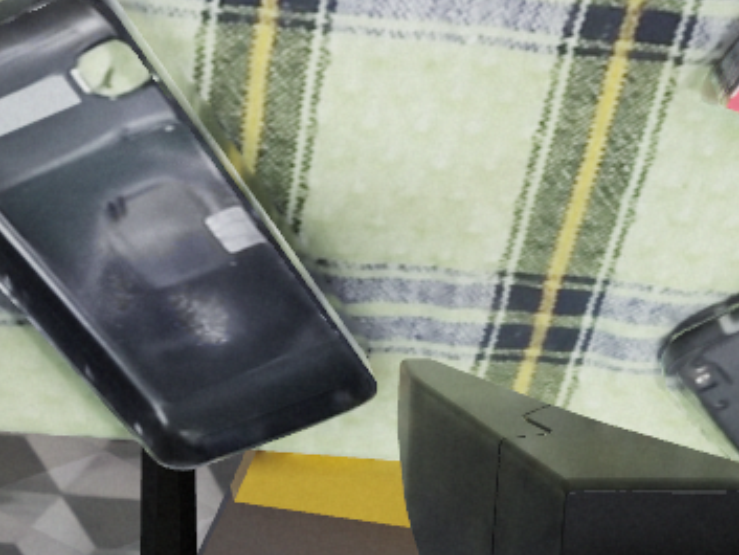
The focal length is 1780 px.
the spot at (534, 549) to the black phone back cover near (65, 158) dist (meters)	0.204
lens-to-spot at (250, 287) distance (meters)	0.373
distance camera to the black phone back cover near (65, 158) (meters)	0.344
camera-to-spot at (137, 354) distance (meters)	0.384
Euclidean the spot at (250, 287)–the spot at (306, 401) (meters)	0.035
